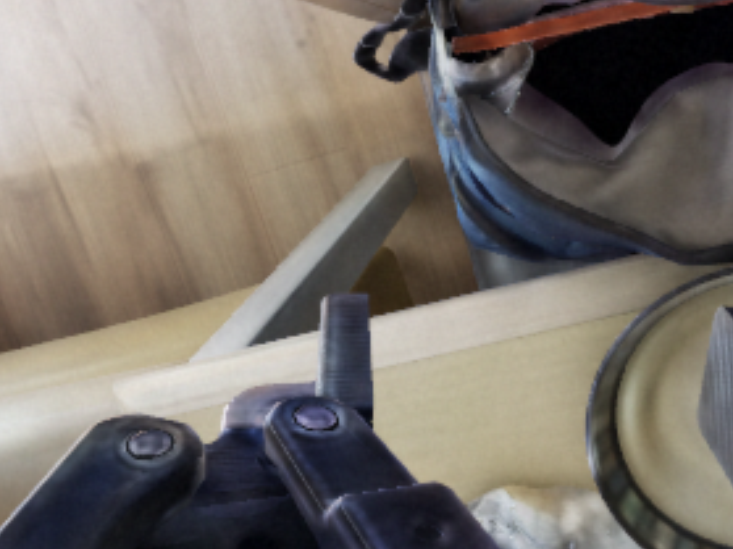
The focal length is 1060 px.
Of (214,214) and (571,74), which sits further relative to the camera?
(214,214)

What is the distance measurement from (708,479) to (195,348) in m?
0.757

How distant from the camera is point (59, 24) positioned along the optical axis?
1472 millimetres

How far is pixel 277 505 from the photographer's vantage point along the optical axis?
11.9 centimetres

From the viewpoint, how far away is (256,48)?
142.2 cm

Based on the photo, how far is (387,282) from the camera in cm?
134.3

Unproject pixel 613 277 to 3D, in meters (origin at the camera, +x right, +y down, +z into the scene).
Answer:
(0.146, 0.001, 0.636)

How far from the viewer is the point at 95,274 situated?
1.585 meters

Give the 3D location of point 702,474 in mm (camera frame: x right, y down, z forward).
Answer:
(199, 118, 640)

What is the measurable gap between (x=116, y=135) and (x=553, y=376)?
1.005 metres

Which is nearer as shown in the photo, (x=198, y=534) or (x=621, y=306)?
(x=198, y=534)

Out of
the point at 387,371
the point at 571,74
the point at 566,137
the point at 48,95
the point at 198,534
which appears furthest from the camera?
the point at 48,95

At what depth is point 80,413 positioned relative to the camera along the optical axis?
3.776ft

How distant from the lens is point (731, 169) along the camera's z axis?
585 mm

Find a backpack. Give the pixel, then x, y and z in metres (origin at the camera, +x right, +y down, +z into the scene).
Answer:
(608, 38), at (0.176, -0.172, 0.777)

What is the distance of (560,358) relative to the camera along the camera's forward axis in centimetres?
65.3

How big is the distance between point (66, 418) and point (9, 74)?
0.602 m

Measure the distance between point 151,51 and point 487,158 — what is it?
100.6cm
